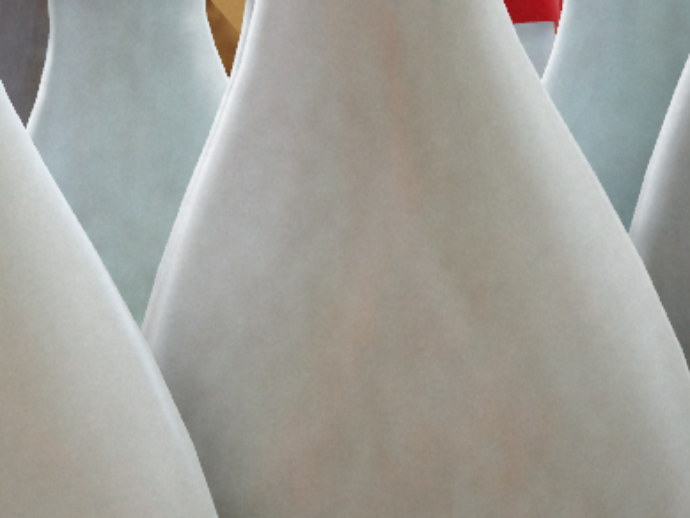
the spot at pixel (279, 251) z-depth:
28.3cm
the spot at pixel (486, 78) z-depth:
29.0cm
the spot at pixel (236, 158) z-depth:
29.1cm
